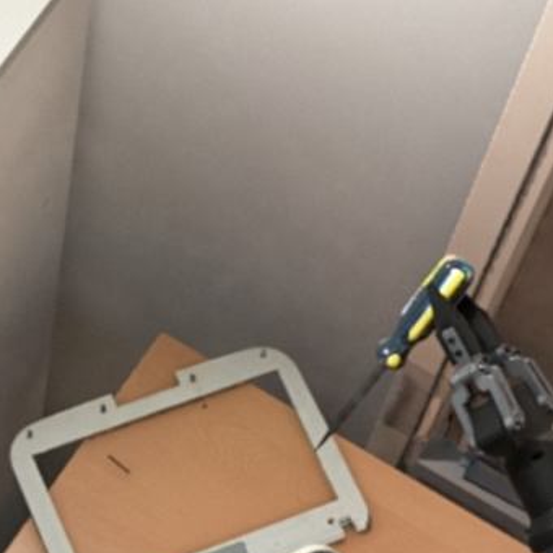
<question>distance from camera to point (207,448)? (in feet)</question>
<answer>roughly 6.9 feet</answer>
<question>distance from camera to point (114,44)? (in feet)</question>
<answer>roughly 6.4 feet</answer>
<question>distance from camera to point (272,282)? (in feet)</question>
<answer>roughly 7.0 feet</answer>
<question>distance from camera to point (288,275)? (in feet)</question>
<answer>roughly 6.9 feet</answer>
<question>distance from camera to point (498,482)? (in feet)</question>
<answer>roughly 7.3 feet</answer>
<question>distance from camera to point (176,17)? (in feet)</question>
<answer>roughly 6.2 feet</answer>
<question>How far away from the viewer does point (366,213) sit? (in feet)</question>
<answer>roughly 6.4 feet</answer>
